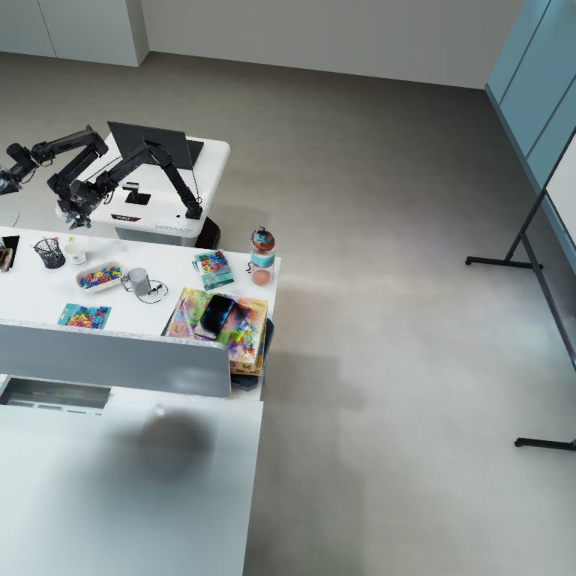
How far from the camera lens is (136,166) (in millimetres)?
1637

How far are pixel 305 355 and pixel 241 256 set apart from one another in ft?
2.742

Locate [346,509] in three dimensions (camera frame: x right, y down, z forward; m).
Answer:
(0.270, 1.030, 1.923)

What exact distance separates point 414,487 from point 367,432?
12.98 inches

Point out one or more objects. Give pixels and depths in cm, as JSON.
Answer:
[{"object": "beige container", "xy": [91, 270], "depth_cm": 169.7}, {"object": "grey mug", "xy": [139, 279], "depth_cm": 170.2}, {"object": "black phone", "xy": [213, 314], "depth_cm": 140.8}, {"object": "clear bottle", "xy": [260, 257], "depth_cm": 161.8}]

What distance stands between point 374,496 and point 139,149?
6.100 feet

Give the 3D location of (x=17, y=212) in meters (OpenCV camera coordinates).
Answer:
(-1.949, -0.543, 2.981)

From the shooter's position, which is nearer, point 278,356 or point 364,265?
point 278,356

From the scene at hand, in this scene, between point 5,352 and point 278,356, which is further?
point 278,356

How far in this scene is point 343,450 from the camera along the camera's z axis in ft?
6.869

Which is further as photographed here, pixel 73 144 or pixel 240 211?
pixel 240 211

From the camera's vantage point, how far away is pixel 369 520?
1903 mm

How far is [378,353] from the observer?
2.470 metres

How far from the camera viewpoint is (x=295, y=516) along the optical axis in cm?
188.9

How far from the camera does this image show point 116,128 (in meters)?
2.025

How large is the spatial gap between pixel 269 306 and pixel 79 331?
2.436 ft

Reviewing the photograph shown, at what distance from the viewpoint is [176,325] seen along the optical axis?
1381 millimetres

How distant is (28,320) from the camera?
5.155 ft
